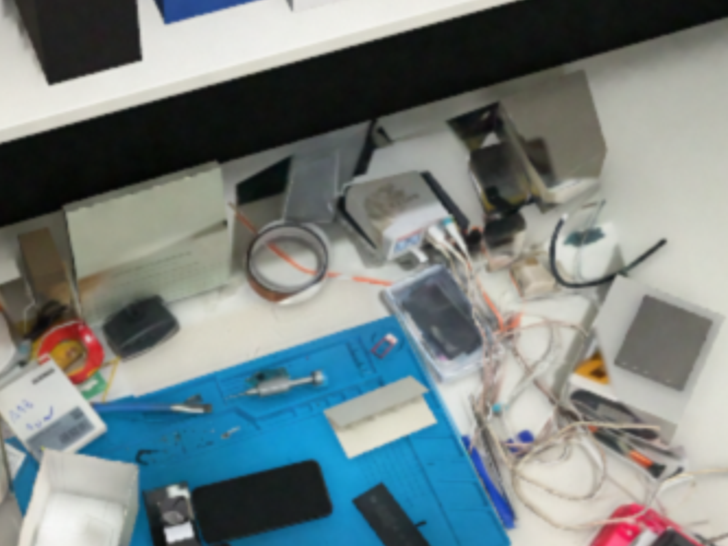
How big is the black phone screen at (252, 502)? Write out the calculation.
Real span ≈ 13.4 cm
Edges: (196, 517), (323, 485)
Span in the image = √((323 − 196)² + (517 − 485)²) = 131 px
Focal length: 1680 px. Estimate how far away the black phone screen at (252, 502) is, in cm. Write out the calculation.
Depth = focal length × real span / span in the image = 1680 × 13.4 / 131 = 171.8 cm
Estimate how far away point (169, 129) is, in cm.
187.9
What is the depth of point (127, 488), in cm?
169.6
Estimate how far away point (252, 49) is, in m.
1.360
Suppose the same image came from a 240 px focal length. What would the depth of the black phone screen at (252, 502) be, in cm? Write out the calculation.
Depth = focal length × real span / span in the image = 240 × 13.4 / 131 = 24.5 cm
